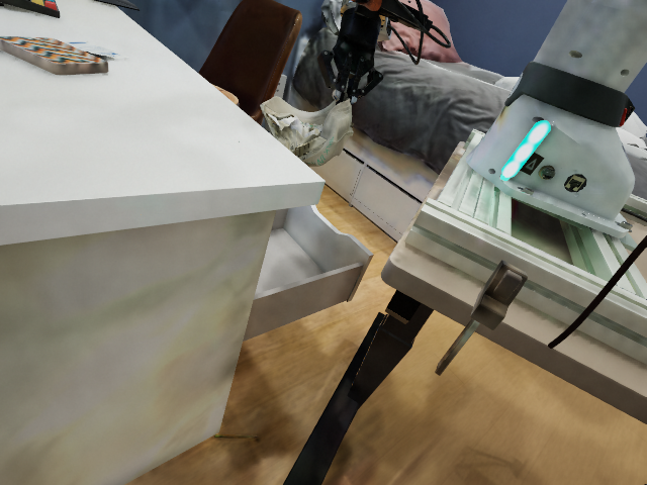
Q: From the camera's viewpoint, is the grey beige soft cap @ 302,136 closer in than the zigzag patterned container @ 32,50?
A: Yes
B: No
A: B: No
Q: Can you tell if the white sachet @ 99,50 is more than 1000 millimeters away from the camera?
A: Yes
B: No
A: B: No
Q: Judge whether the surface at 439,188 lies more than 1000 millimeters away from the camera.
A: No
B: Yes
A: A: No
